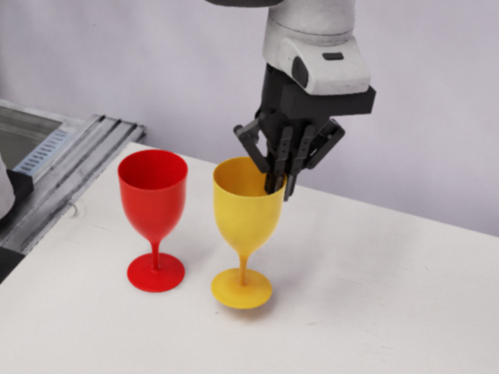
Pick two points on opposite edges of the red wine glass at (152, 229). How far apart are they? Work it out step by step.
True size ≈ 18.4 cm
Edge pixels: (152, 149), (152, 292)
Apparent size = 292 - 149 = 143 px
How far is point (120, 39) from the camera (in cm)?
132.8
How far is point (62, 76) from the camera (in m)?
1.423
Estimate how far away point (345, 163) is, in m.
1.283
